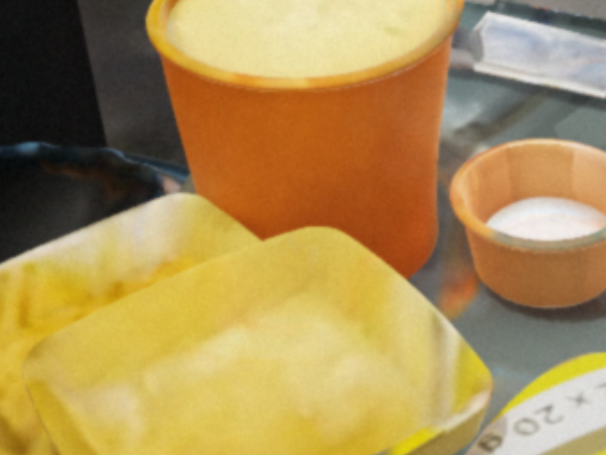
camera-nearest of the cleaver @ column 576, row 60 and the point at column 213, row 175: point at column 213, row 175
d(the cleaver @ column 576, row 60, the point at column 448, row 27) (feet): 1
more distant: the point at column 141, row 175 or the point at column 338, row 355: point at column 141, row 175
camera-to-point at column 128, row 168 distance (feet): 5
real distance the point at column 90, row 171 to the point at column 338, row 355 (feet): 2
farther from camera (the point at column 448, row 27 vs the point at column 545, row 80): point at column 545, row 80
